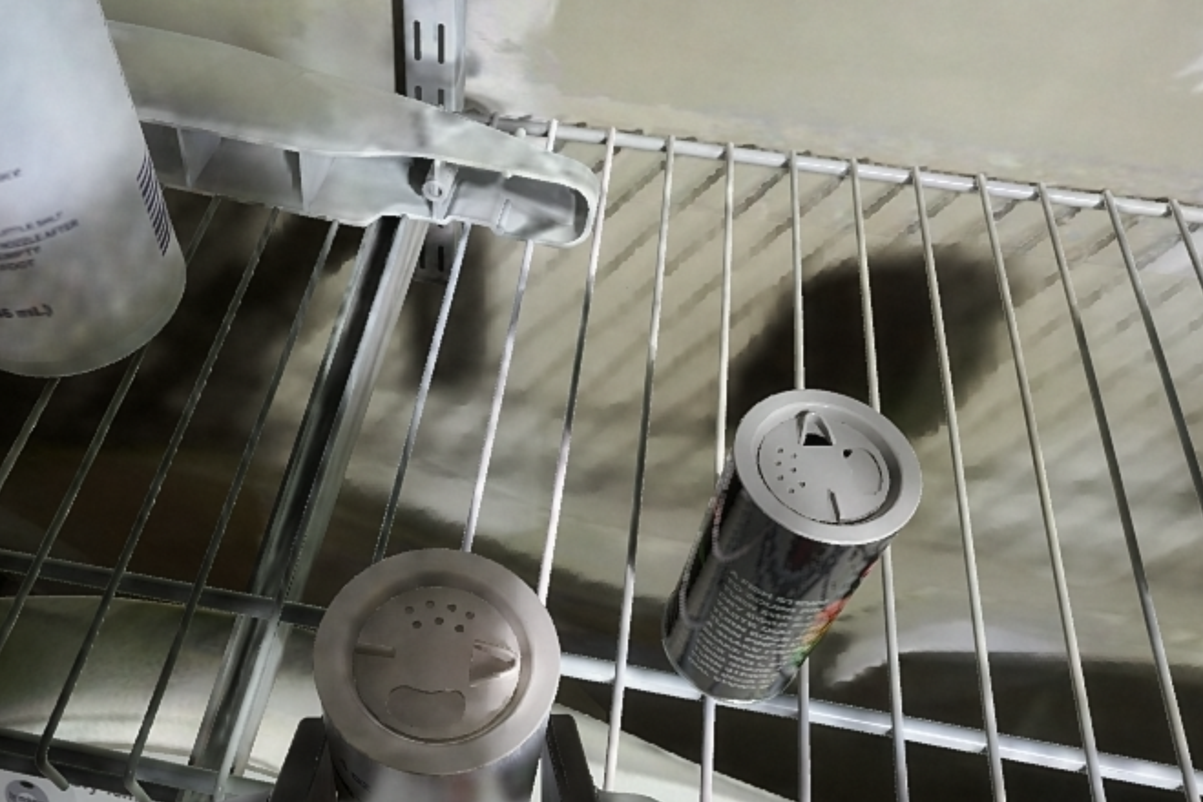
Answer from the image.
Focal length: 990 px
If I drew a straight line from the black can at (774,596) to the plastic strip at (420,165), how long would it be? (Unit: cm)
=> 24.5 cm.
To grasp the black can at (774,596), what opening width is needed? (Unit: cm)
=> 3.8 cm.
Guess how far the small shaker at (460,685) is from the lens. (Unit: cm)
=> 16.2 cm.
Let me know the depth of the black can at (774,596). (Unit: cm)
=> 22.5 cm.
